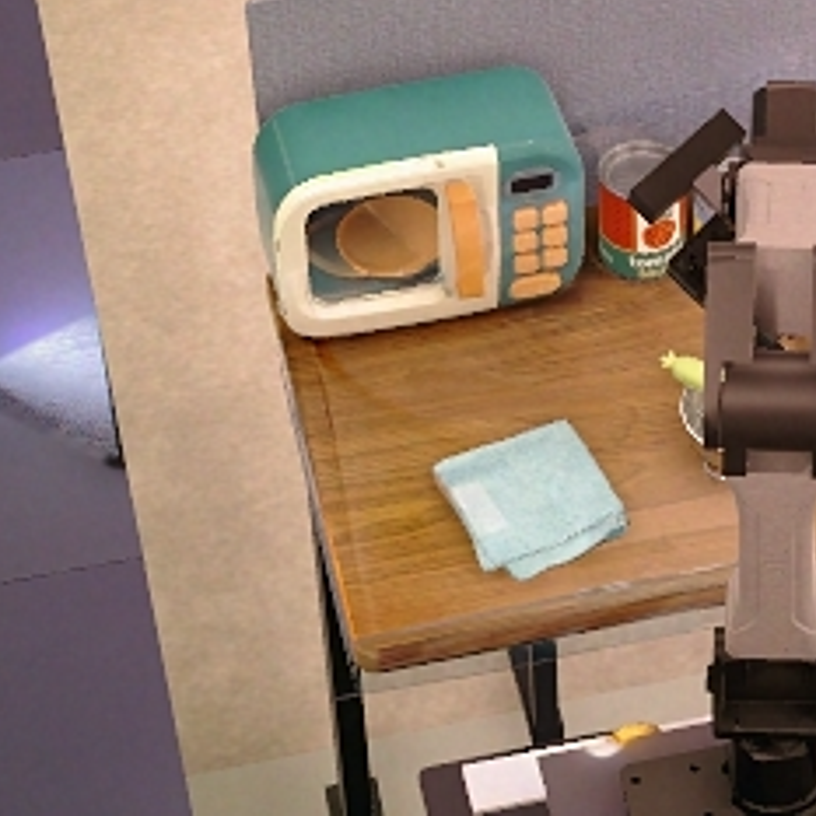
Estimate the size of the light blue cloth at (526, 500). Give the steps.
Real span: about 10.6 cm
Edge pixels: (469, 529), (596, 466)
Apparent span = sqrt((596 - 469)^2 + (529 - 466)^2) = 142 px
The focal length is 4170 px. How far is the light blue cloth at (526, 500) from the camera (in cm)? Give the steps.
Distance = focal length * real span / apparent span = 4170 * 10.6 / 142 = 311.3 cm
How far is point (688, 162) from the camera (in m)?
2.87
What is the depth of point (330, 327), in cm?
309.5
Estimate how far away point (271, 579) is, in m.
3.83
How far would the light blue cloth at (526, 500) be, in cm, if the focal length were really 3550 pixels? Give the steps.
Distance = focal length * real span / apparent span = 3550 * 10.6 / 142 = 265.0 cm
